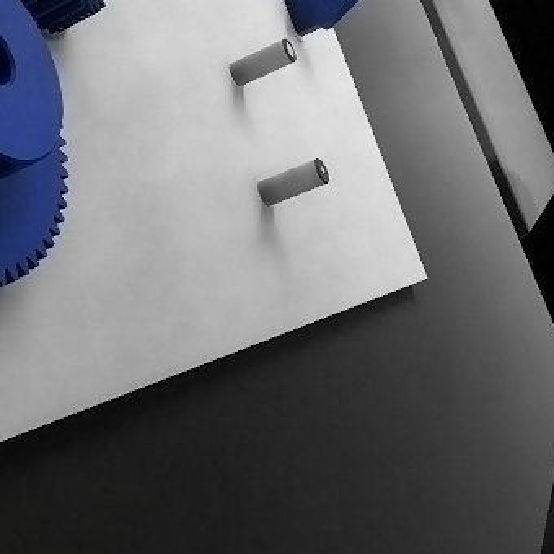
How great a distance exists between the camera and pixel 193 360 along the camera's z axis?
0.202 metres

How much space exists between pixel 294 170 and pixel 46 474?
13.0 centimetres

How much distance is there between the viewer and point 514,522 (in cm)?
43.0

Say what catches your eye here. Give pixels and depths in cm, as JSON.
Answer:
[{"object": "blue block", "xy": [305, 12], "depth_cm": 35.7}]

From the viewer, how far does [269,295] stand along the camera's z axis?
250mm

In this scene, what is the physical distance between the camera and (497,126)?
177.0 cm

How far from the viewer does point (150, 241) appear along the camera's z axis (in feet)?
0.659

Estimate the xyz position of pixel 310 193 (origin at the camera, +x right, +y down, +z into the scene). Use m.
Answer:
(0.011, -0.027, 0.309)

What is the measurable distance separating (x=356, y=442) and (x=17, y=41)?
186 millimetres

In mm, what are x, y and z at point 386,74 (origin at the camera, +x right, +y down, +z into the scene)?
(60, -111, 525)

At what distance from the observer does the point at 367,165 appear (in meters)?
0.388

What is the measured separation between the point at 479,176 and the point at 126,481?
551 millimetres

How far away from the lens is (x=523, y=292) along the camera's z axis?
681mm

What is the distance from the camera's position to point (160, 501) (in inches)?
7.37
